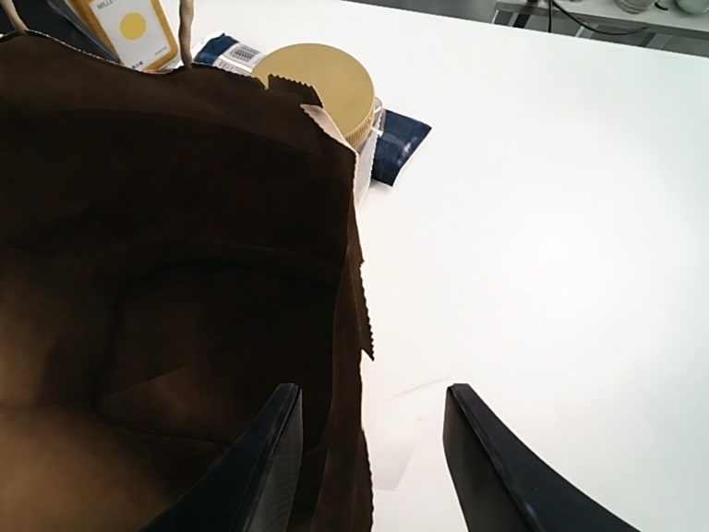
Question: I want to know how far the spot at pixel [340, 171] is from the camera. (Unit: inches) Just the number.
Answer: 8

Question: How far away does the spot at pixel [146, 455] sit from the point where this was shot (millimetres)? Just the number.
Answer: 254

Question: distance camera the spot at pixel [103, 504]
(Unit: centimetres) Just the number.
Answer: 19

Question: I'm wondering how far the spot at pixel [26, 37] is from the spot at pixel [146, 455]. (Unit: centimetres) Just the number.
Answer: 23

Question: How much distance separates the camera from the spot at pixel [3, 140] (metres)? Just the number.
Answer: 0.21

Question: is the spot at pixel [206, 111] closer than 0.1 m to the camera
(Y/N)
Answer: N

